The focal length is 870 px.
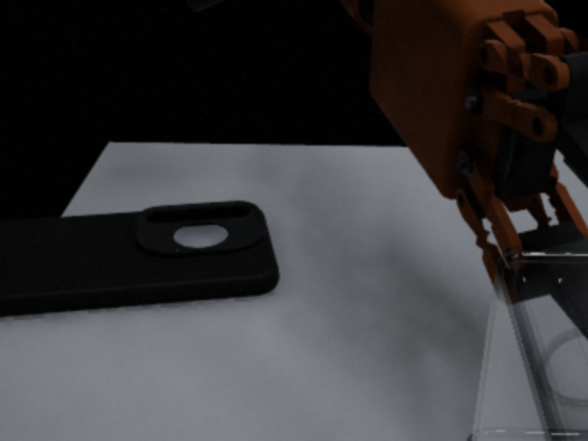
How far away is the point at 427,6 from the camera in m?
0.334

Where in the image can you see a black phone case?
(104, 253)

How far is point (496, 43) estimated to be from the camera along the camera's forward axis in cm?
30.0

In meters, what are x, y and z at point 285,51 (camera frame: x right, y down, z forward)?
(-0.014, -0.276, 1.425)

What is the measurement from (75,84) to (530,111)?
4.022ft

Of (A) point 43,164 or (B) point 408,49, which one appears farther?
(A) point 43,164

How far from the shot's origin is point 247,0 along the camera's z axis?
1.364 m

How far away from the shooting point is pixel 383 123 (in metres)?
1.488

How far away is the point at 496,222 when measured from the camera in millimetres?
324

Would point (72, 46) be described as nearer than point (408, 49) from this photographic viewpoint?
No

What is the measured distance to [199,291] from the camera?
392 millimetres

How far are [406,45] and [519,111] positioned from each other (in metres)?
0.084

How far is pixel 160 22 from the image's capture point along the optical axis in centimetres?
138.4

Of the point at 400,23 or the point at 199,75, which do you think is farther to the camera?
the point at 199,75

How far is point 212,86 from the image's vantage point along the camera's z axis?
143.8 centimetres

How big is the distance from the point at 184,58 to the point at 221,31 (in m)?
0.081

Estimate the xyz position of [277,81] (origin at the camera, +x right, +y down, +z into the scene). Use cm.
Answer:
(-2.7, -23.0, 144.8)

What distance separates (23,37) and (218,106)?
0.325 metres
